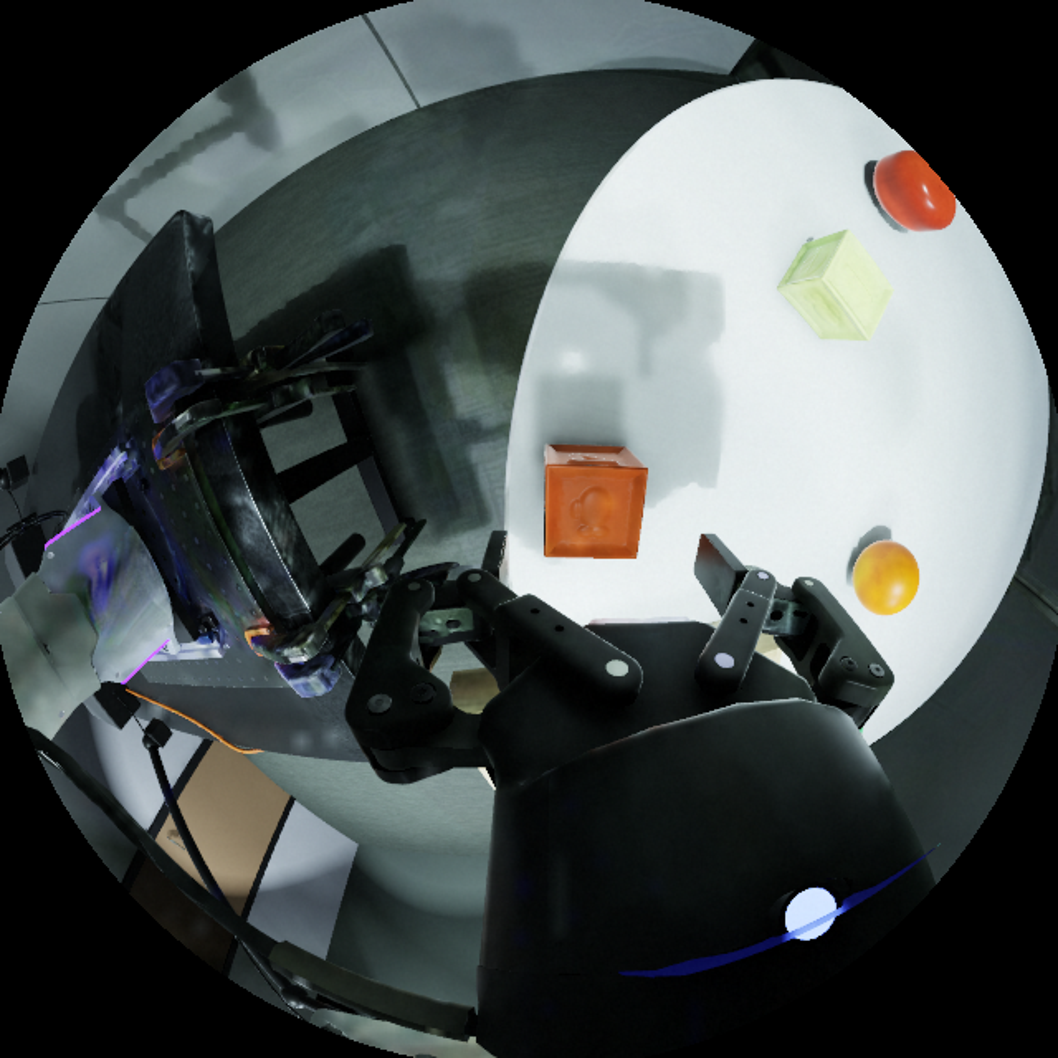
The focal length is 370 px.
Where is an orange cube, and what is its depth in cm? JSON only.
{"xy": [604, 496], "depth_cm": 19.4}
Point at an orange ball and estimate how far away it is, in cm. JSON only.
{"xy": [883, 574], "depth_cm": 21.2}
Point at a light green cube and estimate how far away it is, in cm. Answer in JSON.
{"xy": [837, 271], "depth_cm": 12.9}
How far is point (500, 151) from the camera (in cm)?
62.1
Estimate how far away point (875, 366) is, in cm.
19.0
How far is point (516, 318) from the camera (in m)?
0.832
